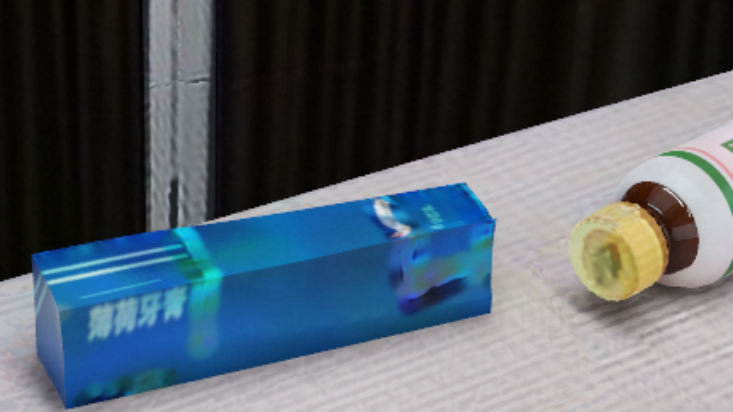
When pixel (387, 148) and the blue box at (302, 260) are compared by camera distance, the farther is pixel (387, 148).
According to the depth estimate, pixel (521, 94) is 141 cm from the camera.
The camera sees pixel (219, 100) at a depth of 138 cm.
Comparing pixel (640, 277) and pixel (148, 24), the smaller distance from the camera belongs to pixel (640, 277).
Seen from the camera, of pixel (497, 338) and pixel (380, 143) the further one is pixel (380, 143).
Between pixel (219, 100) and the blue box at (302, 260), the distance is 55 cm.
